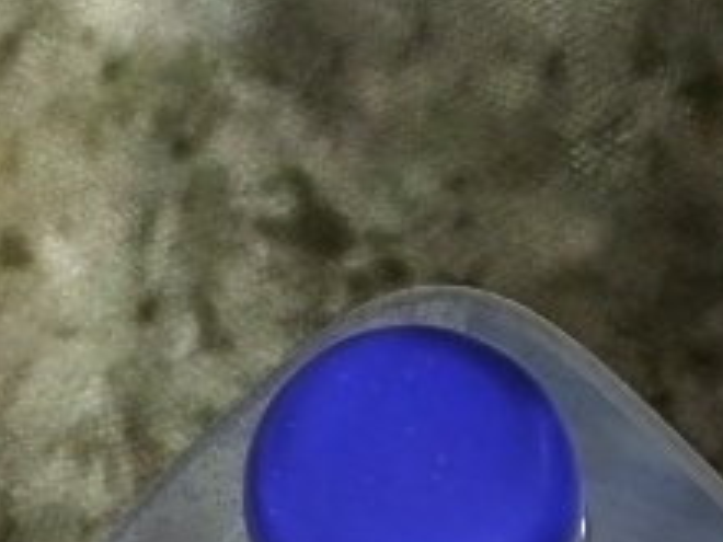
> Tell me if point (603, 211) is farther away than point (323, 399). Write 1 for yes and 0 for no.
1
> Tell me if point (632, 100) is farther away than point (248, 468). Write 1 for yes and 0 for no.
1
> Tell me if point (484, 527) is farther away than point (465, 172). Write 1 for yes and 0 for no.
0
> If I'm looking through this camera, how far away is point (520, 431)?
423 millimeters
